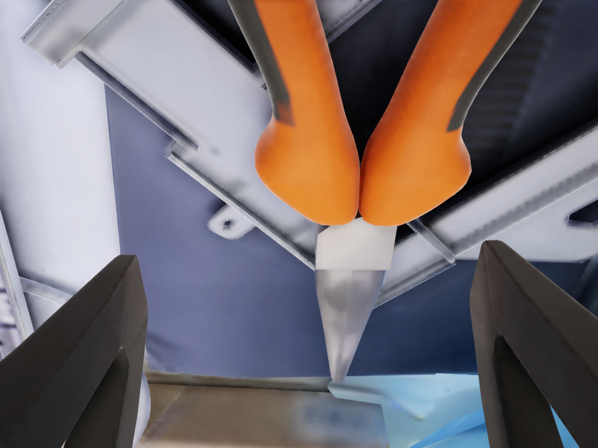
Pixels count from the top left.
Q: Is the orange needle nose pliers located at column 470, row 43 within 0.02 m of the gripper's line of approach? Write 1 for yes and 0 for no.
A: 0
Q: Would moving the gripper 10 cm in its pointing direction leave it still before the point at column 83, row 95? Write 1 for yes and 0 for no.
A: 0
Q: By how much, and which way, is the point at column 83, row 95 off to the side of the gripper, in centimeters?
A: Estimate: 5.0 cm left.
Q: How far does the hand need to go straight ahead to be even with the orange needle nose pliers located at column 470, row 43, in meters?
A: Roughly 0.027 m.
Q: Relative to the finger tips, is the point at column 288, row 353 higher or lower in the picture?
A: In the picture, the point at column 288, row 353 appears lower than the finger tips.
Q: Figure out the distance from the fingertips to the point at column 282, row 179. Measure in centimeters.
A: Something like 2.7 cm.
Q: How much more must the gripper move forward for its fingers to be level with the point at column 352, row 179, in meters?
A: Approximately 0.029 m.
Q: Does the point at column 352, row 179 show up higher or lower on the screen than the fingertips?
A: The point at column 352, row 179 is higher in the photo.
